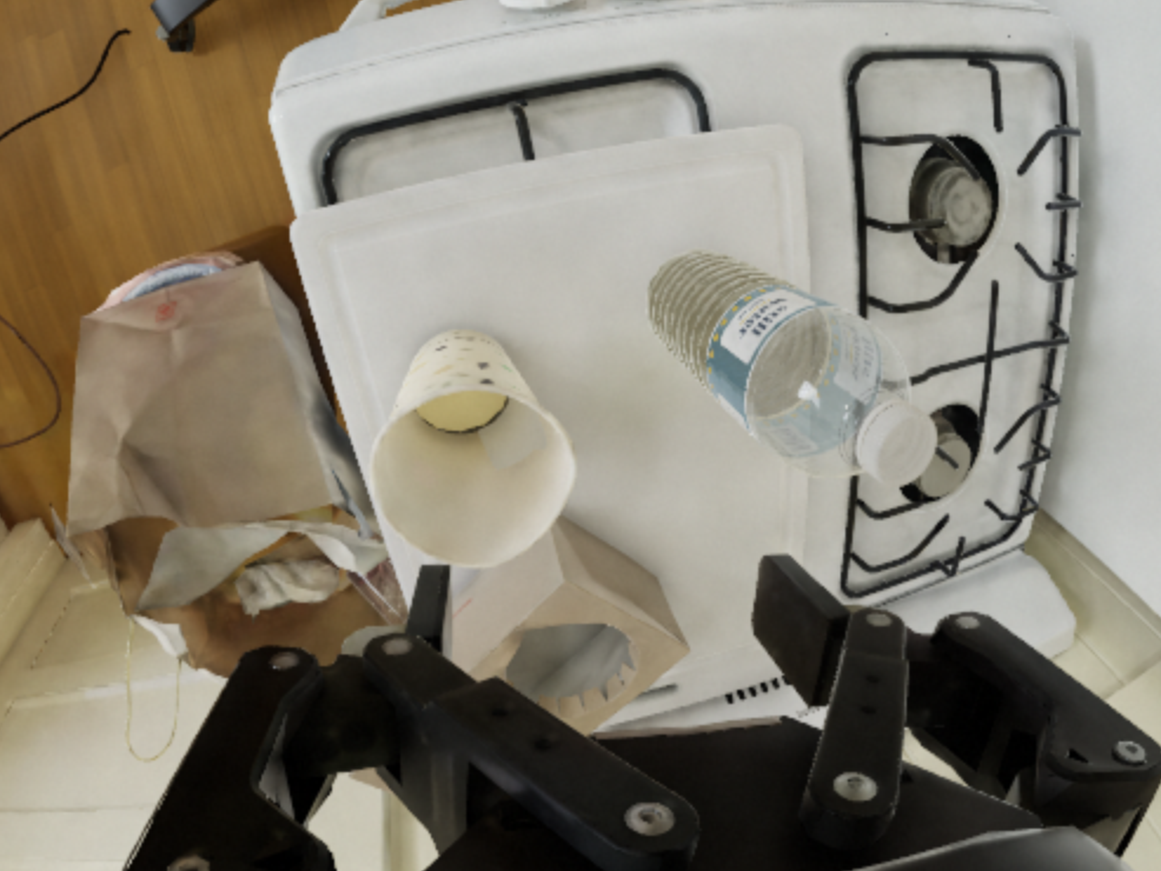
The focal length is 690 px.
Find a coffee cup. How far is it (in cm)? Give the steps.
Location: (458, 495)
Opposite edges: (403, 382), (529, 546)
Span in the image = √((529 - 403)² + (546 - 382)²) = 207 px
True span ≈ 9.5 cm
Depth = focal length · true span / span in the image = 690 · 9.5 / 207 = 31.7 cm
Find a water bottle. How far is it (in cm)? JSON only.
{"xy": [787, 354], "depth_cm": 23.1}
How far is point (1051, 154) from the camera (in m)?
0.404
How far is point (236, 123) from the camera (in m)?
1.159
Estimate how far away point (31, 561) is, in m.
1.382
